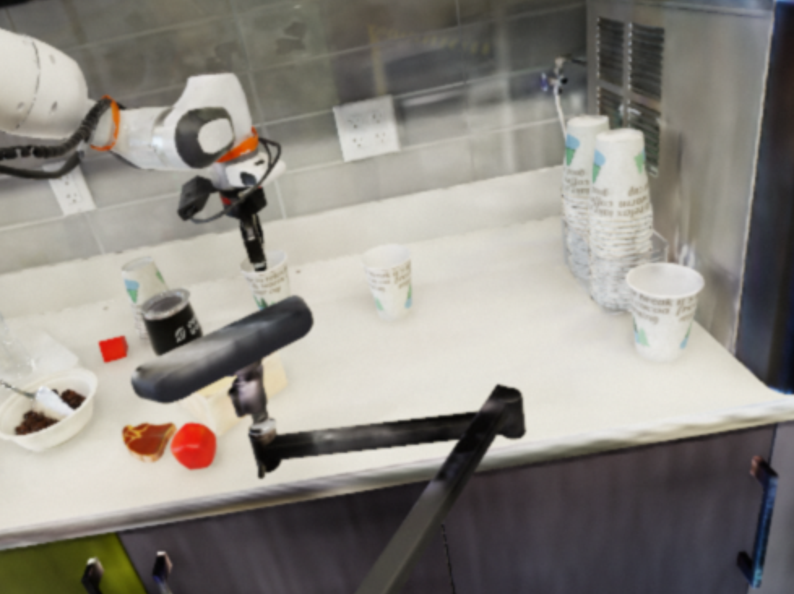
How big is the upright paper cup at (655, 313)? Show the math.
Actual span ≈ 13.4 cm
Edge pixels: (643, 356), (670, 263)
Apparent span = √((670 − 643)² + (356 − 263)²) = 97 px
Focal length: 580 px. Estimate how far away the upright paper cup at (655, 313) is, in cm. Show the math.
Distance from the camera = focal length × actual span / apparent span = 580 × 13.4 / 97 = 80.1 cm
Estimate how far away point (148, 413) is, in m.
0.911
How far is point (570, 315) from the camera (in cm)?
92.2
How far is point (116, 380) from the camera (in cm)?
100.9
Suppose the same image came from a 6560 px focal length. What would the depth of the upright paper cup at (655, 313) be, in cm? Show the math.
Distance from the camera = focal length × actual span / apparent span = 6560 × 13.4 / 97 = 906.2 cm
